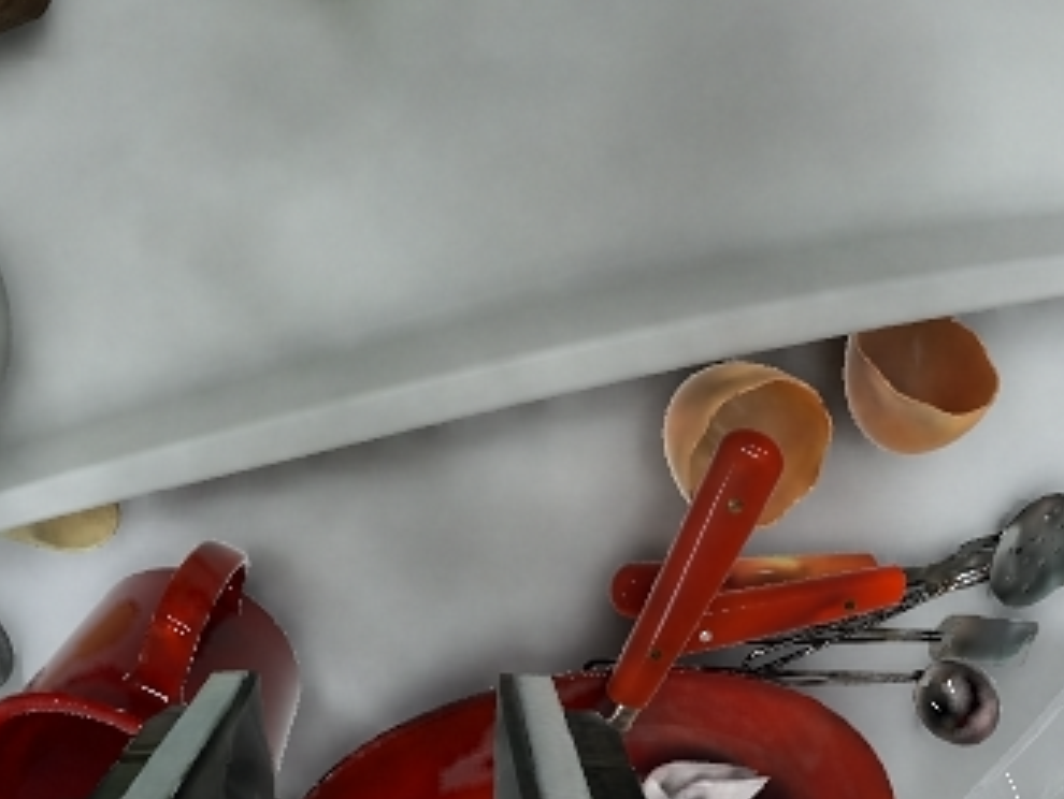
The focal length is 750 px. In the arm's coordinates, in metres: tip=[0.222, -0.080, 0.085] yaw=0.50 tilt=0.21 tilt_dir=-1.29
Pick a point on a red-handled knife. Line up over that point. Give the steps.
Red-handled knife: at (727, 497)
Going straight down, the gripper lands at: (437, 443)
Gap right in the picture ≈ 0.070 m
Gap up in the picture ≈ 0.004 m
Picture right, in the arm's axes = (cos(yaw), sin(yaw)) = (cos(0.50), sin(0.50)) = (0.878, 0.479)
Picture up, in the arm's axes = (-sin(yaw), cos(yaw)) = (-0.479, 0.878)
Move = gap right × picture right + gap up × picture up = 0.070 × (0.878, 0.479) + 0.004 × (-0.479, 0.878) = (0.060, 0.037) m
Target = tip + move = (0.222, -0.080) + (0.060, 0.037) = (0.282, -0.043) m
Length of the move = √(0.060² + 0.037²) = 0.070 m
Lined up before moving (within 0.02 m)? 0.070 ≥ 0.02, so no
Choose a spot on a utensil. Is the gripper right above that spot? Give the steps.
Utensil: at (739, 578)
Going straight down, the gripper lands at: (437, 443)
Gap right in the picture ≈ 0.093 m
Gap up in the picture ≈ -0.037 m
Picture right, in the arm's axes = (cos(yaw), sin(yaw)) = (cos(0.50), sin(0.50)) = (0.878, 0.479)
Picture up, in the arm's axes = (-sin(yaw), cos(yaw)) = (-0.479, 0.878)
Move = gap right × picture right + gap up × picture up = 0.093 × (0.878, 0.479) + (-0.037) × (-0.479, 0.878) = (0.099, 0.012) m
Target = tip + move = (0.222, -0.080) + (0.099, 0.012) = (0.321, -0.068) m
Length of the move = √(0.099² + 0.012²) = 0.100 m
Lined up (within 0.02 m)? 0.100 ≥ 0.02, so no
